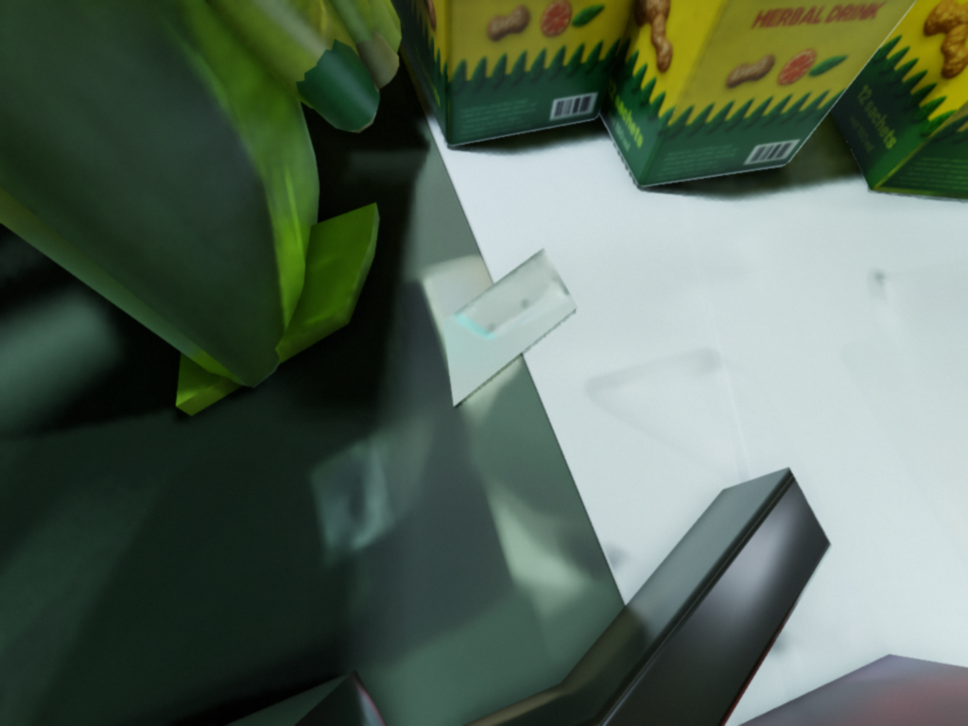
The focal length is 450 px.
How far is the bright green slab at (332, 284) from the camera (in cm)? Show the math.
Physical size ~ 1.7 cm
Endpoints: (304, 276), (360, 292)
Apparent size = sqrt((360 - 304)**2 + (292 - 276)**2) = 58 px
Distance = focal length * physical size / apparent size = 450 * 1.7 / 58 = 13.2 cm
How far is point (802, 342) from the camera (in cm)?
14.5
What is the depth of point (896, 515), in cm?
12.2
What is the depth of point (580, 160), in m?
0.175
